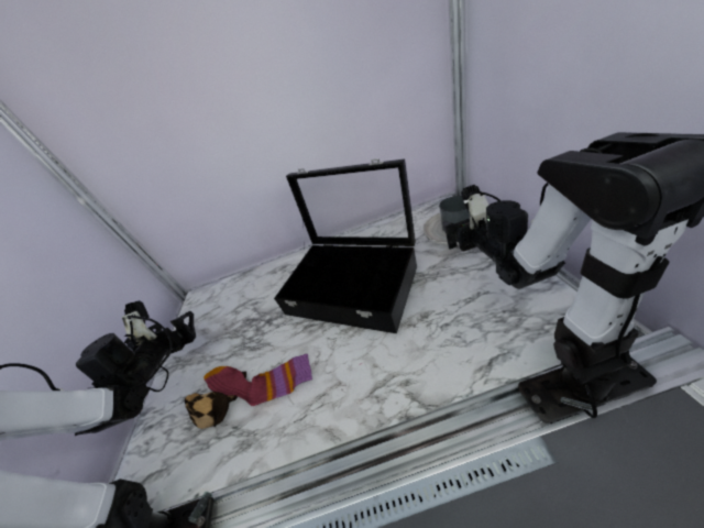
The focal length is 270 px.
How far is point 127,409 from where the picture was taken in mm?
484

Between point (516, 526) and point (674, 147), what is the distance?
504mm

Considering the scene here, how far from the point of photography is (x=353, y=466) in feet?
1.616

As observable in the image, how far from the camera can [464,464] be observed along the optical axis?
45.0cm

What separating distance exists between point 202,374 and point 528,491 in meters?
0.756

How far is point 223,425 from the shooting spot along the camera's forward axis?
620 millimetres

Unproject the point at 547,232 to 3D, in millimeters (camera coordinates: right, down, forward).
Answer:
(285, -46, 397)

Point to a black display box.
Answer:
[338,196]

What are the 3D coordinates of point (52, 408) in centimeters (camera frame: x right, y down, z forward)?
(-42.8, 20.7, 38.8)

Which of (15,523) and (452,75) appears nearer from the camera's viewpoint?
(15,523)

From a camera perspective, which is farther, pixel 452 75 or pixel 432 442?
pixel 452 75

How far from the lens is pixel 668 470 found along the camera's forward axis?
38.6 cm

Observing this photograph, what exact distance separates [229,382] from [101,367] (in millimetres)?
268

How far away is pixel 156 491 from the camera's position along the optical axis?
554 mm

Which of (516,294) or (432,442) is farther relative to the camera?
(516,294)

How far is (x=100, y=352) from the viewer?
49.6cm

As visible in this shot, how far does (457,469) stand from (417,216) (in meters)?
0.785

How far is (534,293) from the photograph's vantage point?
0.648 metres
